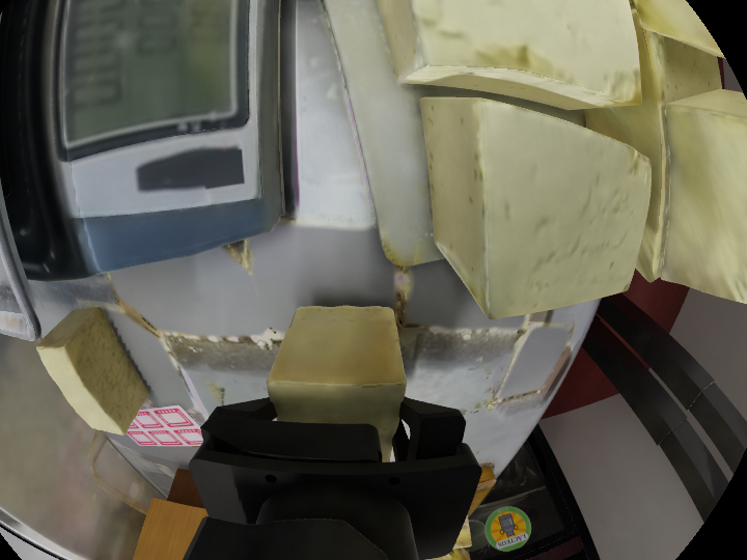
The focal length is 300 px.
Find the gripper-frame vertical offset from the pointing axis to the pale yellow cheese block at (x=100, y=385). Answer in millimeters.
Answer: Down: 18 millimeters.
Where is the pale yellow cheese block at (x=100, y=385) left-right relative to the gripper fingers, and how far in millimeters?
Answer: Left: 218 millimeters.
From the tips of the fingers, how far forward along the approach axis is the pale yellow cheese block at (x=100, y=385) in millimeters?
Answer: 5 millimeters.
